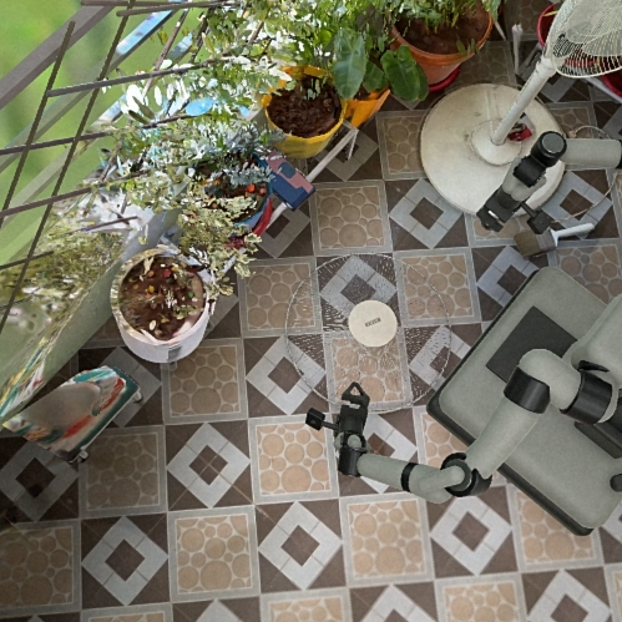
Operator: how far is it the metal plant stand at (600, 87) to the potted plant at (418, 86)
Answer in m. A rough figure will do. Return JSON.
Robot: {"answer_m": 0.6}
Operator: Between the point at (607, 146) and the point at (205, 304), what's the distance, in m? A rough figure will do. Return JSON.
Robot: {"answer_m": 0.9}
Operator: Straight-line distance, the point at (464, 473) to the point at (524, 186), in m? A rough figure will do. Return JSON.
Robot: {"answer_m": 0.6}
